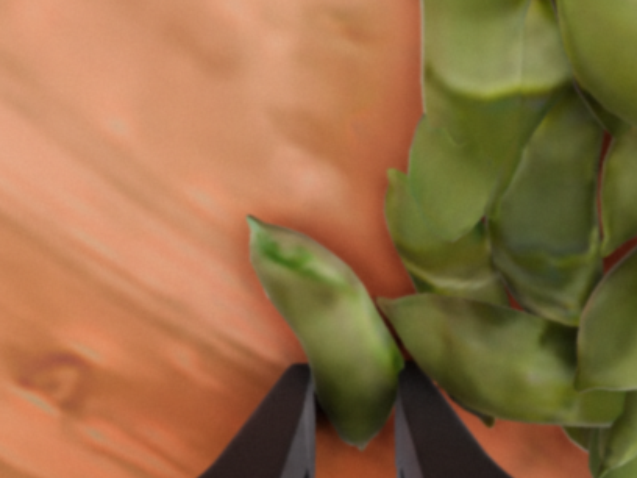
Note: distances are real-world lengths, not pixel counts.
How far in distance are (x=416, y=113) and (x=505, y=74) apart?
0.63 inches

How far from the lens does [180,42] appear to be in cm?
10.5

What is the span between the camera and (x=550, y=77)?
3.62 inches

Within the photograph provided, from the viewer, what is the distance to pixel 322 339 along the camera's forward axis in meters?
0.103

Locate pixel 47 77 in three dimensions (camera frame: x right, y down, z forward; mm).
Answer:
(-34, -20, 107)

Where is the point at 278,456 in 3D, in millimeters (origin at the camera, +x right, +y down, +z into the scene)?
(-4, 22, 83)

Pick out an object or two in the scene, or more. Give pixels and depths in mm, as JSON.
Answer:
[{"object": "pod", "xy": [348, 363], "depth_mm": 103}]

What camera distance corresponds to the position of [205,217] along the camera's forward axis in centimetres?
11.2

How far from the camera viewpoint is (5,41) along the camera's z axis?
4.16 inches

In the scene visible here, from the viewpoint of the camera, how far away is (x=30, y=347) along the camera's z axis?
0.119 m

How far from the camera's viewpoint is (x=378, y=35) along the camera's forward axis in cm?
10.3

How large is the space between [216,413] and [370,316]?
0.102ft

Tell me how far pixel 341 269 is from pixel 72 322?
0.040 metres

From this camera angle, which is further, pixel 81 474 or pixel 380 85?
pixel 81 474

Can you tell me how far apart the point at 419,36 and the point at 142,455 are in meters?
0.073

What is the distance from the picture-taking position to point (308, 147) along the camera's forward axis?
10.8 centimetres

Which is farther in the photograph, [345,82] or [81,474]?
[81,474]
